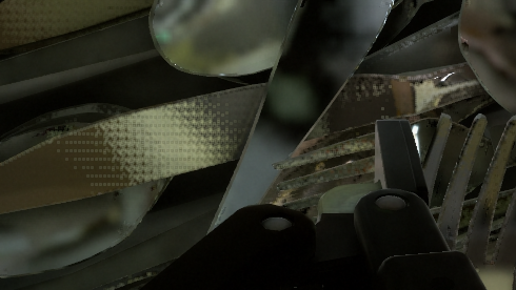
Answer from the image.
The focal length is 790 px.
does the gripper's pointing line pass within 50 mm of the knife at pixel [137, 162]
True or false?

False.

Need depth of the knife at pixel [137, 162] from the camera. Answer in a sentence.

The camera depth at the knife at pixel [137, 162] is 223 mm.

